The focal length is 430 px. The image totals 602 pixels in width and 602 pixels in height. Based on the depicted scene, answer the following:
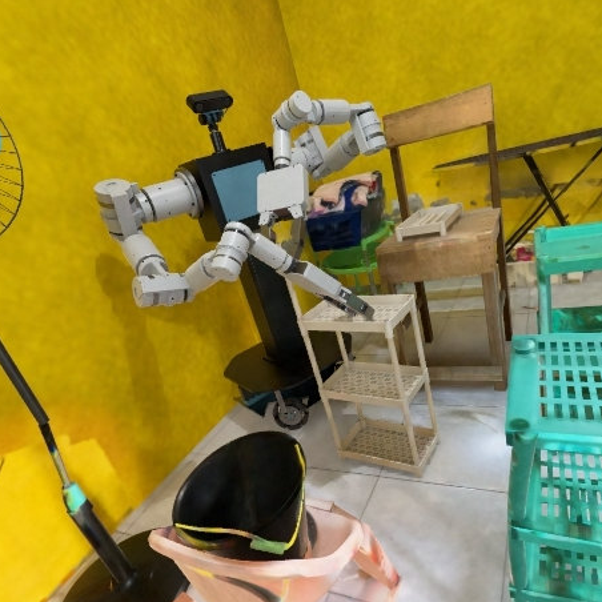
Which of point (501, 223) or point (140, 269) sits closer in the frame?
point (140, 269)

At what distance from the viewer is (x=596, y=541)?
52.9 cm

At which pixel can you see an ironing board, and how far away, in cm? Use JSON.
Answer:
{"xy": [525, 153], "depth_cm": 213.5}

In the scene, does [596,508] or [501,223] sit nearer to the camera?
[596,508]

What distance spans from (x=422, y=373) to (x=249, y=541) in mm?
793

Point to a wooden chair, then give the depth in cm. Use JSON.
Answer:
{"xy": [485, 223], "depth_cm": 154.7}

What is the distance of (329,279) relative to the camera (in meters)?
1.12

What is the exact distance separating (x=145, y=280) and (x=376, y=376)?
0.78 m

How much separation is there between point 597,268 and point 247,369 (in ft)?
4.36

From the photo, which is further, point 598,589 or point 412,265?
point 412,265

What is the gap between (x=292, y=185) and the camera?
129.6cm

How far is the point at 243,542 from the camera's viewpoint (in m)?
0.73

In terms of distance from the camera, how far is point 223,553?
75.5 centimetres

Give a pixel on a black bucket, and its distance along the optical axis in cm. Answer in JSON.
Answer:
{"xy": [263, 480], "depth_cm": 96.2}

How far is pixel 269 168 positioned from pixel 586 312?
120.4 centimetres

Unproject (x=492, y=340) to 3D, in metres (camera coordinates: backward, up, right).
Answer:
(-1.540, -0.146, 0.716)

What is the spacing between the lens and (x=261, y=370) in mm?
1792

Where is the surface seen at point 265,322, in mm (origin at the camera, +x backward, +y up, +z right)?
(-1754, -92, -139)

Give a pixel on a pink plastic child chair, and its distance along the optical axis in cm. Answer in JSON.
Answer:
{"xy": [224, 590], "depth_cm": 73.9}

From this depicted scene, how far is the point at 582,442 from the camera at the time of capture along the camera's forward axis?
0.49 m

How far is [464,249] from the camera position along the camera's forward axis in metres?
1.47
